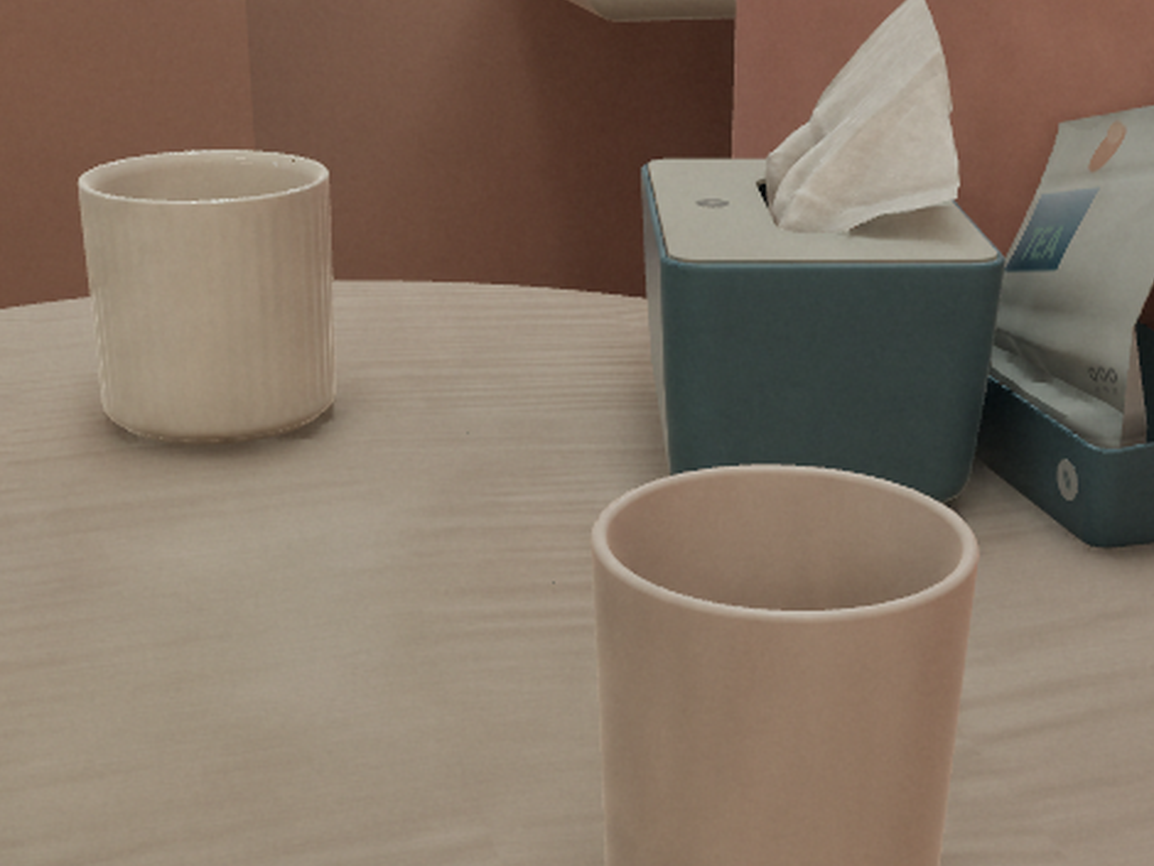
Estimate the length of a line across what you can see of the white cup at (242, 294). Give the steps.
True size ≈ 8.8 cm
Endpoints: (91, 305), (333, 289)
Size in the image = √((333 - 91)² + (305 - 289)²) = 243 px
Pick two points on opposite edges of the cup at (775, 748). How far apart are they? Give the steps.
True size ≈ 6.9 cm
Endpoints: (599, 748), (954, 748)
Size in the image = 954 - 599 = 355 px
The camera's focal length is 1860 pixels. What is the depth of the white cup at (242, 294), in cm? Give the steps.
Depth = focal length × true size / size in the image = 1860 × 8.8 / 243 = 67.4 cm
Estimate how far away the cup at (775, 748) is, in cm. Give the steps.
Depth = focal length × true size / size in the image = 1860 × 6.9 / 355 = 36.2 cm
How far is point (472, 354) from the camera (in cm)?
79.9
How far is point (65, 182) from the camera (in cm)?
248.6
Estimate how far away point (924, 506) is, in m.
0.380
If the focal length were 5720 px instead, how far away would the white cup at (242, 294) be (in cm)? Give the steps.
Depth = focal length × true size / size in the image = 5720 × 8.8 / 243 = 207.1 cm
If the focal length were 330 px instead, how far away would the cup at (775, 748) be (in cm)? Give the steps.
Depth = focal length × true size / size in the image = 330 × 6.9 / 355 = 6.4 cm
